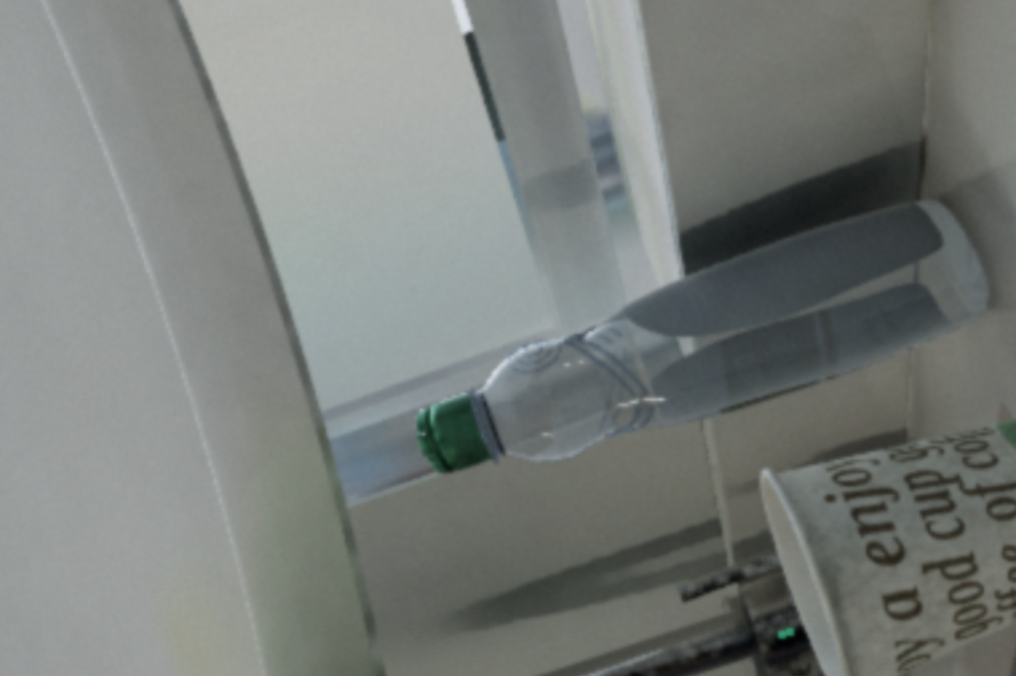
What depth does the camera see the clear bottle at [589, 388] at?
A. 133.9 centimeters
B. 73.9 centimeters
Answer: B
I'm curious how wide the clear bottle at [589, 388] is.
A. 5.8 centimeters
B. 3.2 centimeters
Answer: A
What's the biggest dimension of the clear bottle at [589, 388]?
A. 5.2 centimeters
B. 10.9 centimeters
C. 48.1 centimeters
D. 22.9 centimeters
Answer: D
